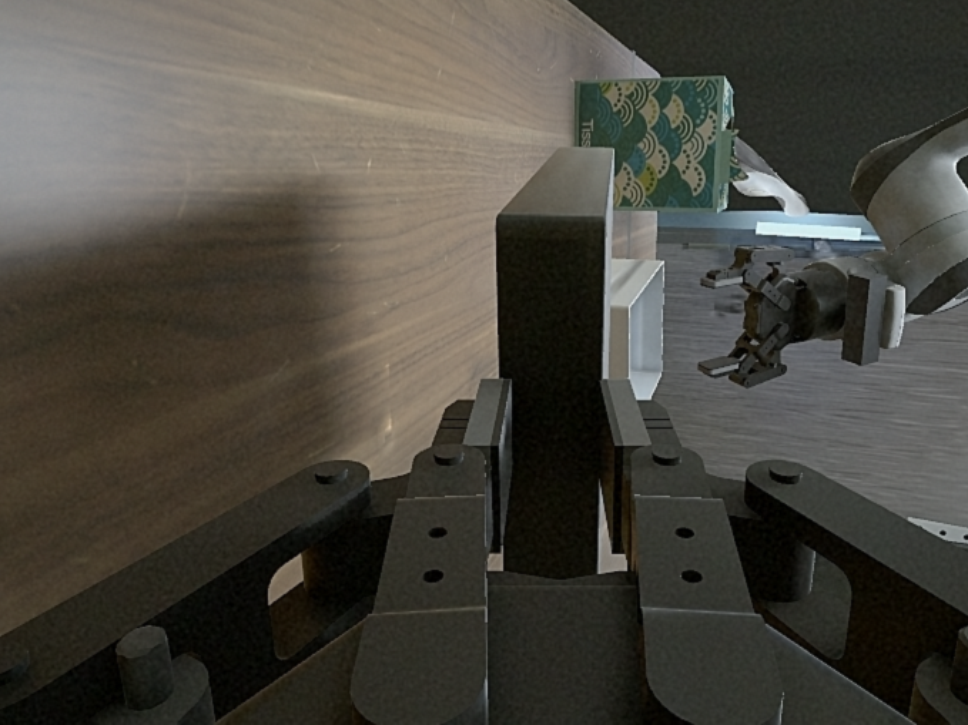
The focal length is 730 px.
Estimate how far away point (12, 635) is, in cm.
8.2
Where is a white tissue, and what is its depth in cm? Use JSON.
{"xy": [757, 168], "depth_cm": 68.2}
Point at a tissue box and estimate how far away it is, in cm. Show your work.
Pixel: (645, 131)
Edge pixels: (658, 78), (663, 212)
Size in pixels = √((663 − 658)² + (212 − 78)²) = 134 px
Actual size ≈ 11.2 cm
Distance from the camera = focal length × actual size / size in pixels = 730 × 11.2 / 134 = 61.0 cm
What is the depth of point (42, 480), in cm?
19.0
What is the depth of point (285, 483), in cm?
11.5
